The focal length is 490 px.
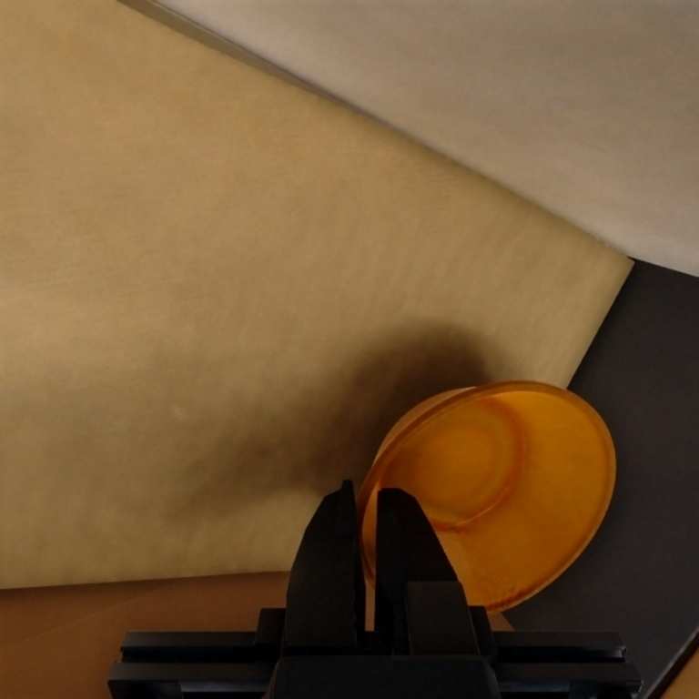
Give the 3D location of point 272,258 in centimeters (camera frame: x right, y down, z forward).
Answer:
(-2.0, -2.3, 12.6)

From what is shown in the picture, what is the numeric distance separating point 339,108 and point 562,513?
136mm

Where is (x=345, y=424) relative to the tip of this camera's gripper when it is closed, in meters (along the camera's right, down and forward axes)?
(-0.006, -0.022, 0.024)

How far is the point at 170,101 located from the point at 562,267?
0.431 feet

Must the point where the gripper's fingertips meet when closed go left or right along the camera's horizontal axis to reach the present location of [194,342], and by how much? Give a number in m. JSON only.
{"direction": "left", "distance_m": 0.044}

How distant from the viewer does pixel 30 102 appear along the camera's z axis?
95 mm

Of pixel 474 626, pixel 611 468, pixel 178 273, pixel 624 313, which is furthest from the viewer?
pixel 624 313

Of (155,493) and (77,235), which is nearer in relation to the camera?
(77,235)

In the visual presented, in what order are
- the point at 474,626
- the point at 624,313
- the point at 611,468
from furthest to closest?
1. the point at 624,313
2. the point at 611,468
3. the point at 474,626

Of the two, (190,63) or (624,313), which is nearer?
(190,63)

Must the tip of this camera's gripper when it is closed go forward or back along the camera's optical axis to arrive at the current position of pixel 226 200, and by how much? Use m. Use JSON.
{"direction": "back", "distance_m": 0.018}

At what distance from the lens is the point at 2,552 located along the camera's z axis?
12.4cm

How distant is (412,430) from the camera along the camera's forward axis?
0.384 ft

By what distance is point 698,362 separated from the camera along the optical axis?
15.9cm

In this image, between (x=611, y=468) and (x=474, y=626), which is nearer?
(x=474, y=626)

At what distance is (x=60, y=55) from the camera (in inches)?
3.71

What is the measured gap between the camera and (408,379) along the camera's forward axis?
161mm

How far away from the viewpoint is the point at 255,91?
0.362 ft

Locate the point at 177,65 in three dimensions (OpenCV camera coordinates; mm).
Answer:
(-36, -60, 102)

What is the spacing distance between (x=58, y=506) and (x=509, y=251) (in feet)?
0.49

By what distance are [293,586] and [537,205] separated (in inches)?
5.11

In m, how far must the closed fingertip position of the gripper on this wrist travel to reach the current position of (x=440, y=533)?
0.04

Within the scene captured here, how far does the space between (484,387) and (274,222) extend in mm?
66

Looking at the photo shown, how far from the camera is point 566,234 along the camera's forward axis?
164mm

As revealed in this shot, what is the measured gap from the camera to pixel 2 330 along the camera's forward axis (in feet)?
0.35

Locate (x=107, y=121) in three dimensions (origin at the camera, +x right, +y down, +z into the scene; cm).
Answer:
(-5.0, -4.7, 10.1)

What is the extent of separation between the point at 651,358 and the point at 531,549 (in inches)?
3.09
